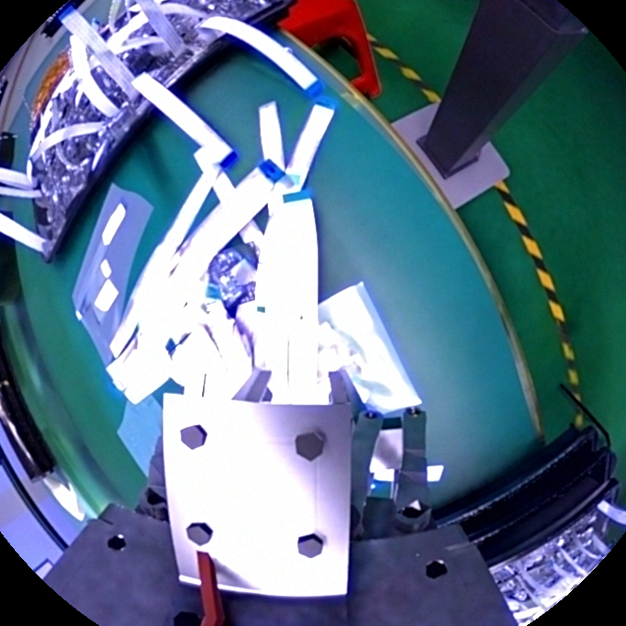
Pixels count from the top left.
Find the distance between the black tray at 83,195 and the camera. Answer in a sentence. Answer: The distance between the lens and the black tray at 83,195 is 18.6 cm.
At what distance from the camera does the electronic components at 93,129 appear? Answer in a sentence. Answer: From where the picture was taken, the electronic components at 93,129 are about 17.3 cm away.
State how much farther from the camera the point at 483,172 is than the plastic bag at 368,344. Answer in a sentence. Answer: Relative to the camera, the point at 483,172 is deeper than the plastic bag at 368,344 by 62.1 cm.
How far off is the black tray at 83,195 from the electronic components at 93,129? Answer in a sentence. Answer: Going straight from the electronic components at 93,129 to the black tray at 83,195 covers 8.0 cm.
In terms of depth, which comes first from the camera: the point at 50,180 or the point at 162,97? Answer in a sentence. Answer: Looking at the point at 50,180 and the point at 162,97, what sits nearer the lens is the point at 162,97.
